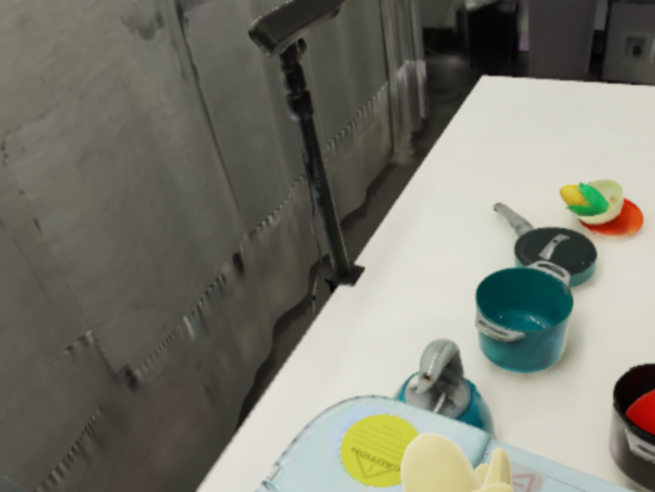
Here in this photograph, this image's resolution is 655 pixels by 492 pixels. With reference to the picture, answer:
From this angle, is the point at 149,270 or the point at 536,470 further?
the point at 149,270

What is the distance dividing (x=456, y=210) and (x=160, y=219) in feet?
1.977

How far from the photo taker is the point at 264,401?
2.586ft

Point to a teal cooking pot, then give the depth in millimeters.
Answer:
[526,309], 828 millimeters

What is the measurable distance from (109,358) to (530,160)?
87.3cm

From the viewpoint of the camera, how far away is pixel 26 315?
1009 mm

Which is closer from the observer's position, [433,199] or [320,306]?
[433,199]

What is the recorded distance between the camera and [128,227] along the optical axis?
1150mm

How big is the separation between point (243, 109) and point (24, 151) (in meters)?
0.659

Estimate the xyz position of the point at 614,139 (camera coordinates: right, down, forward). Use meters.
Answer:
(0.536, -0.199, 1.150)

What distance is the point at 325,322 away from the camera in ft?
2.898

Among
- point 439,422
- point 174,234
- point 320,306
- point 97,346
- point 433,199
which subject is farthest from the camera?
point 320,306

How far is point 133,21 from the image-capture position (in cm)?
115.3

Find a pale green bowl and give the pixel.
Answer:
(612, 190)

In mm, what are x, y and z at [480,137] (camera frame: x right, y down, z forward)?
(303, -214, 1226)

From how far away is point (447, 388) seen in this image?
2.144 feet

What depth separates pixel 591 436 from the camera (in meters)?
0.682

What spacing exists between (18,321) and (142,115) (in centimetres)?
44.9

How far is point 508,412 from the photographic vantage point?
2.369 ft

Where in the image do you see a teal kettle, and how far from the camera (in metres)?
(480, 409), 0.660 metres
